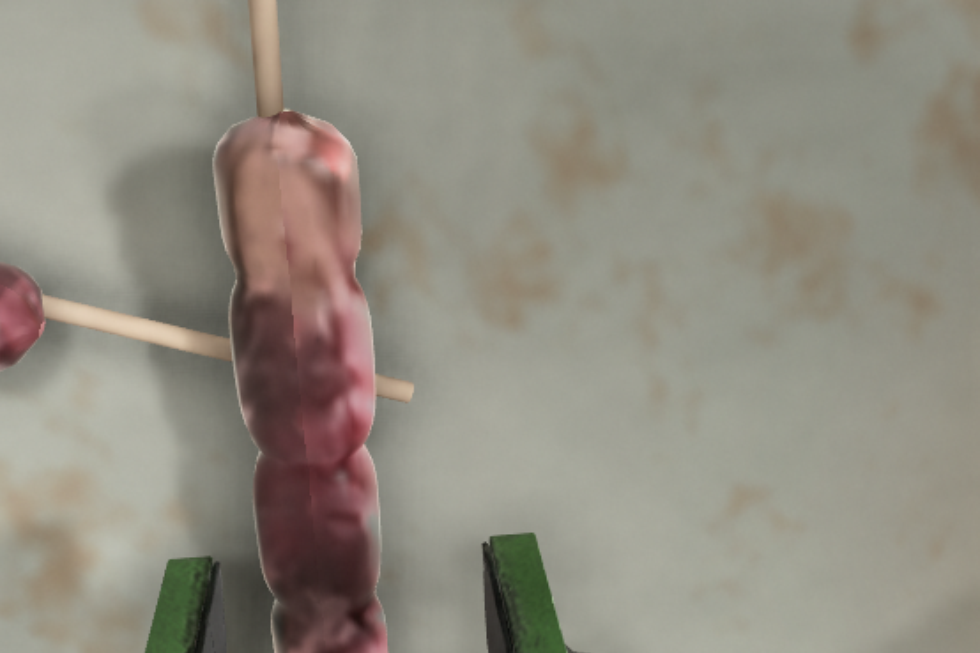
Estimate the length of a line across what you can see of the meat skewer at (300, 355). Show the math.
Physical size ≈ 2.4 cm
Opposite edges: (233, 362), (373, 348)
Size in pixels = √((373 − 233)² + (362 − 348)²) = 141 px
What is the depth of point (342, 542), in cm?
17.1
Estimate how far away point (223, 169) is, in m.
0.145
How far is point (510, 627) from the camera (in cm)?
13.3
